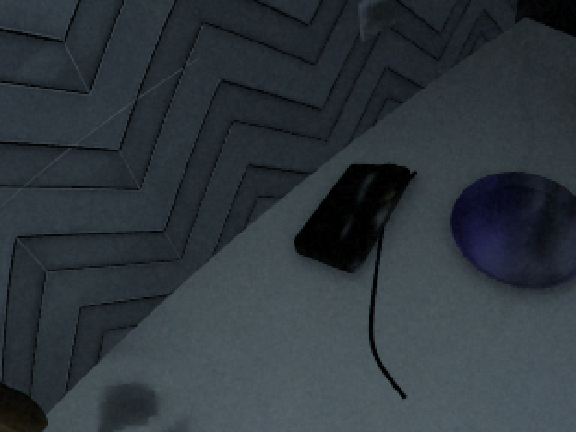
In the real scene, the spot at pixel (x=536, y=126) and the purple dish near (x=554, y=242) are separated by 26.5 cm, point to point.
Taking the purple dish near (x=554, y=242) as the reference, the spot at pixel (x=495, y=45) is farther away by 34.6 cm.
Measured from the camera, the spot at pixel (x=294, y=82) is 70.7 cm away.
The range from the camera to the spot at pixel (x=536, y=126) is 83.0 cm.
